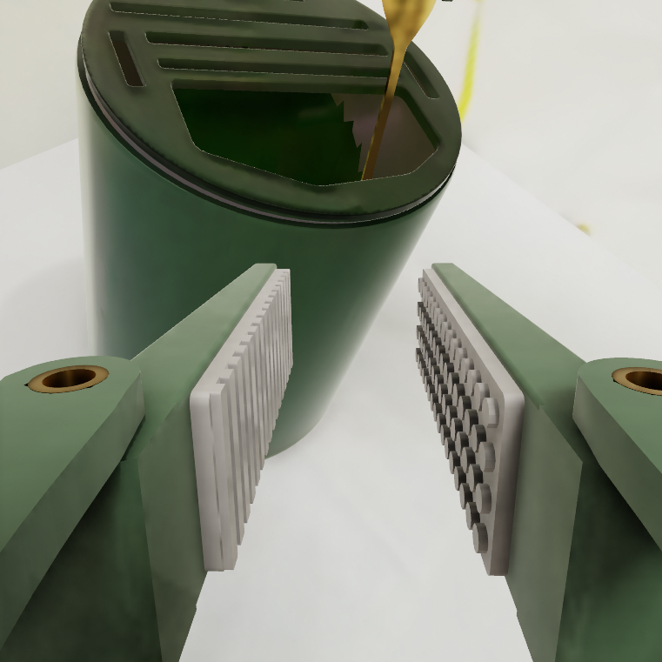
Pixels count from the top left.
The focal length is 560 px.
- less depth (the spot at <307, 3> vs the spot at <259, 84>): spot at <259, 84>
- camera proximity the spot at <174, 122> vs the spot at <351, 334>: spot at <174, 122>
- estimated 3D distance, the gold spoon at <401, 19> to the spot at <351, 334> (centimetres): 12.6
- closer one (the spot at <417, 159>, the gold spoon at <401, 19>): gold spoon at <401, 19>
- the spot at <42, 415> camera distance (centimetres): 3.9
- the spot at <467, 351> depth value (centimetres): 7.3
